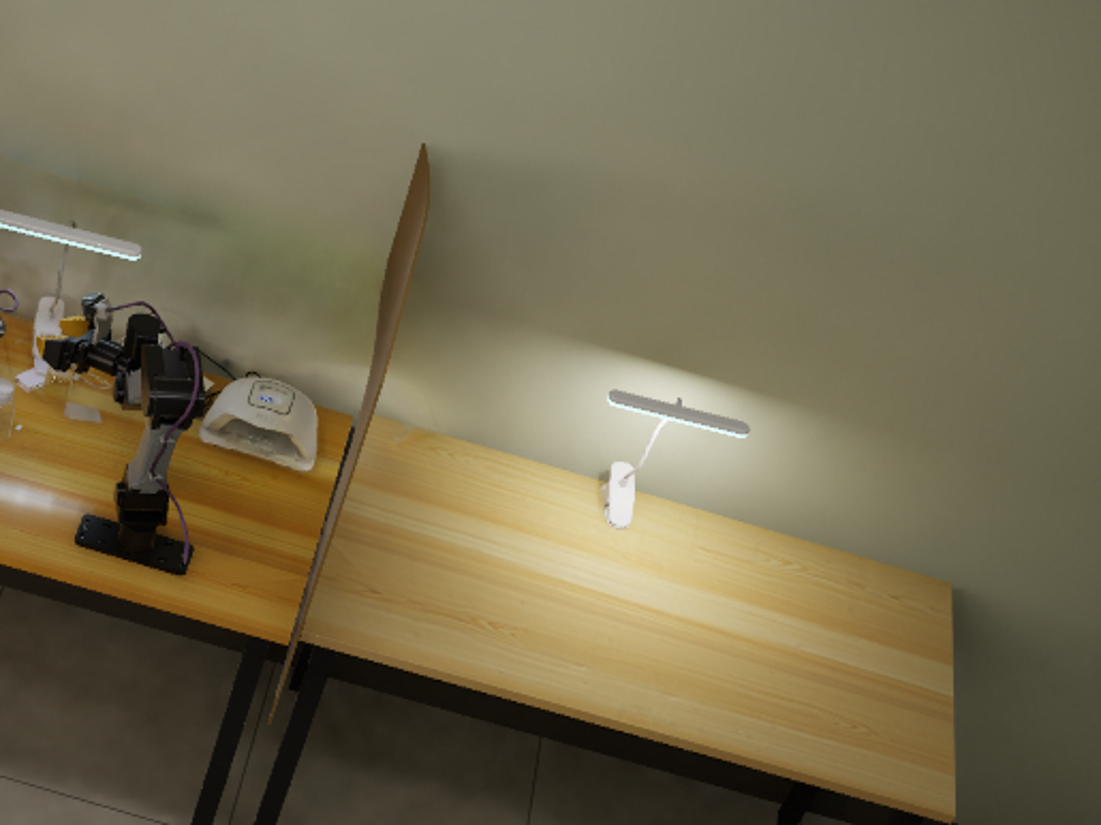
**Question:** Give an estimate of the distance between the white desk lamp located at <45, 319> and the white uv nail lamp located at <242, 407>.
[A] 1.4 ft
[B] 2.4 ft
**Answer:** A

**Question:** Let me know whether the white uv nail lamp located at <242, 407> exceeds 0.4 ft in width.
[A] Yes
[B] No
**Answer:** A

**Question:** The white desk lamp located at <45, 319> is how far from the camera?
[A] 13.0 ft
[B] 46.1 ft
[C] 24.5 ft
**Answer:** A

